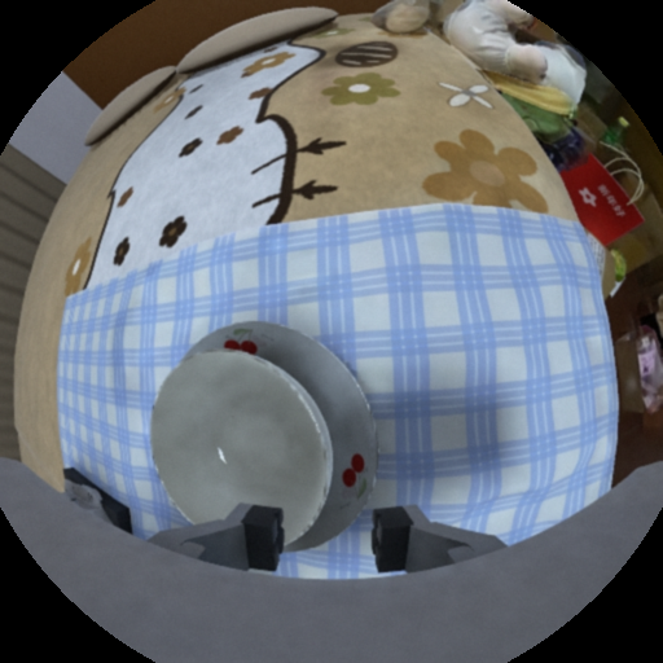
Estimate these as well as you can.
(1) The plain white bowl @ x=262, y=434 — depth?
Solution: 0.19 metres
(2) Pixel x=359, y=479 — depth?
Solution: 0.16 metres
(3) Pixel x=232, y=446 — depth?
Solution: 0.19 metres
(4) Pixel x=308, y=462 — depth?
Solution: 0.17 metres
(5) Pixel x=323, y=402 — depth?
Solution: 0.19 metres
(6) Pixel x=165, y=402 — depth?
Solution: 0.16 metres
(7) Does pixel x=284, y=500 lie beyond 0.3 metres of the camera? (yes/no)
Solution: no
(8) I want to know how far the plain white bowl @ x=262, y=434 is from pixel x=284, y=500.
Solution: 0.06 metres
